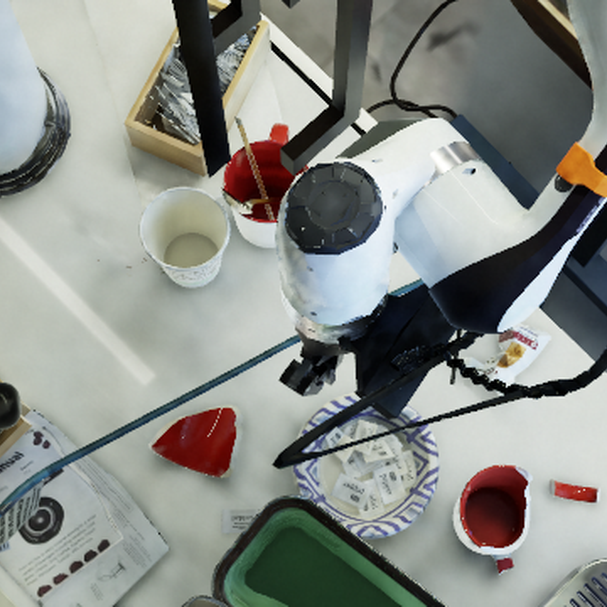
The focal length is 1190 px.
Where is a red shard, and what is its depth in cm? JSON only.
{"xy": [209, 451], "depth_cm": 123.9}
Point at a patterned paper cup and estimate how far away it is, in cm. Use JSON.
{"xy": [172, 235], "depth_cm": 128.2}
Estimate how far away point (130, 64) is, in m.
1.34
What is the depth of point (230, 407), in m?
1.25
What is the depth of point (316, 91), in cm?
142.2
